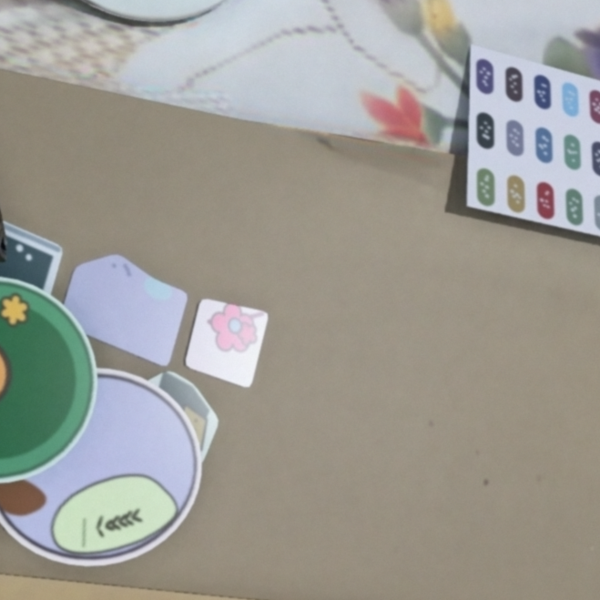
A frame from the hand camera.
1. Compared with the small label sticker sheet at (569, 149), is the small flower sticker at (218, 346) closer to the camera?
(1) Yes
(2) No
(1) Yes
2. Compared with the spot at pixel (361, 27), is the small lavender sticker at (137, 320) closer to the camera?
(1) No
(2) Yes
(2) Yes
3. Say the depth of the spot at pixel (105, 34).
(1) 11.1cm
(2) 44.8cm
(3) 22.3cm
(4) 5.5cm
(3) 22.3cm
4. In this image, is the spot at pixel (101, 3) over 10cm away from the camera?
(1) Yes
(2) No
(1) Yes
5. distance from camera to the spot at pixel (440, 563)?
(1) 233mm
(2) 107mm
(1) 233mm
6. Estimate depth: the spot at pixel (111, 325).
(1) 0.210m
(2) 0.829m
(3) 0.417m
(1) 0.210m
